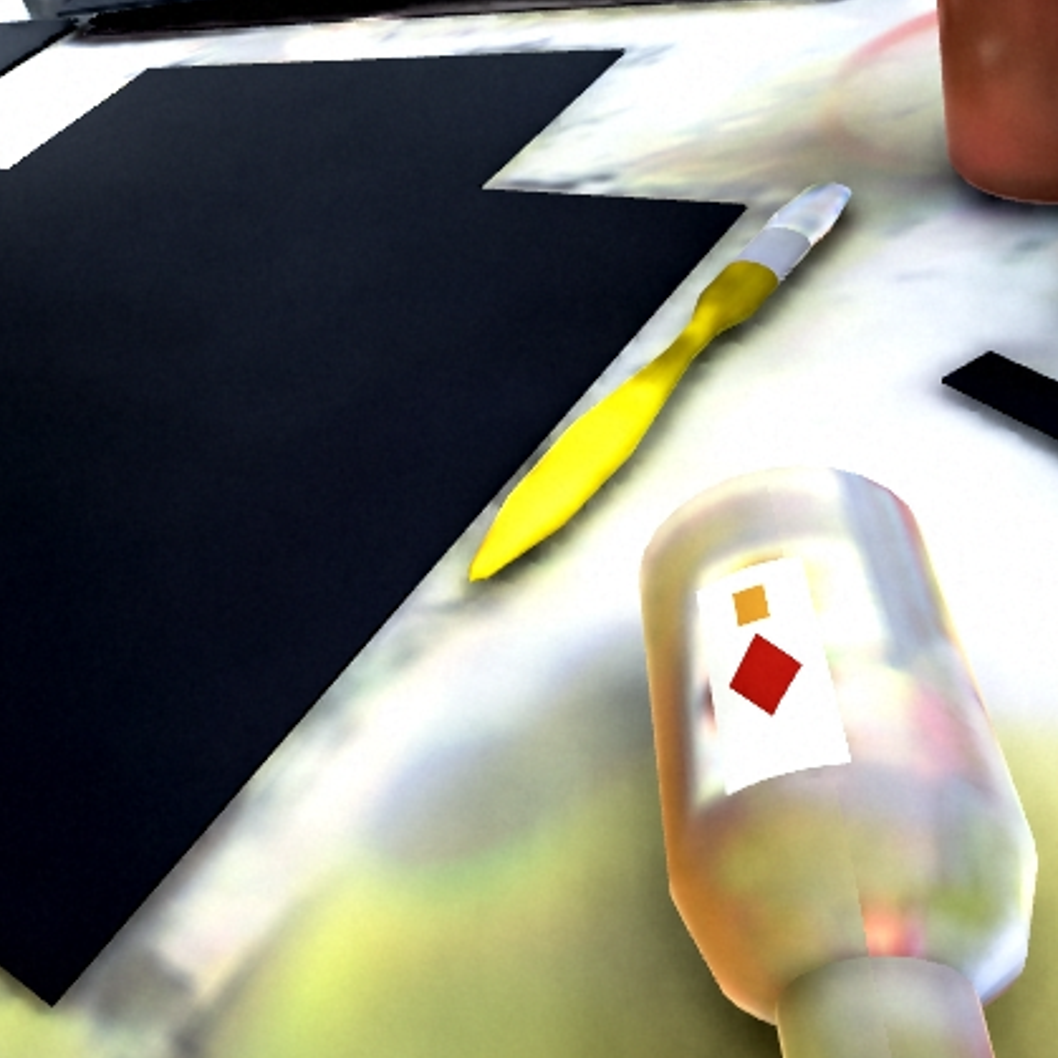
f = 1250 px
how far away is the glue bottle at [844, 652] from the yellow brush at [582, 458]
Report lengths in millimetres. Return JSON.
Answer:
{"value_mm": 154}
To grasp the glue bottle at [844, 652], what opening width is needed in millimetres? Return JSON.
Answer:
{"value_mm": 58}
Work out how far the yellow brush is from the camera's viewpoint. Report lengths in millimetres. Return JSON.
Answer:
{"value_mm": 369}
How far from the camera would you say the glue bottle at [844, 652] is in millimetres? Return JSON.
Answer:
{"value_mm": 223}
